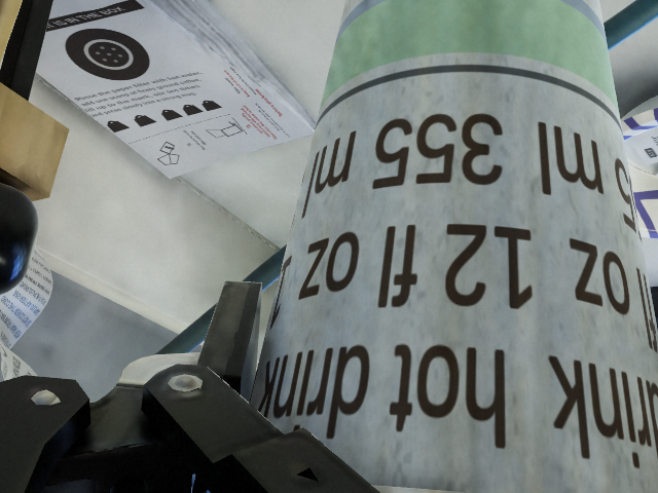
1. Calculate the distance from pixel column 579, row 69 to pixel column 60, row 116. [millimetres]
about 396 millimetres
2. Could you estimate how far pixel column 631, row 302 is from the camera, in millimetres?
about 135 millimetres
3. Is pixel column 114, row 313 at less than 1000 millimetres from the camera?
yes
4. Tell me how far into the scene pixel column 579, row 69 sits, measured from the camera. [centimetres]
about 15.2 centimetres
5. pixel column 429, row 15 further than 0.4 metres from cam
no
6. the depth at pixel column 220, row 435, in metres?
about 0.101 metres
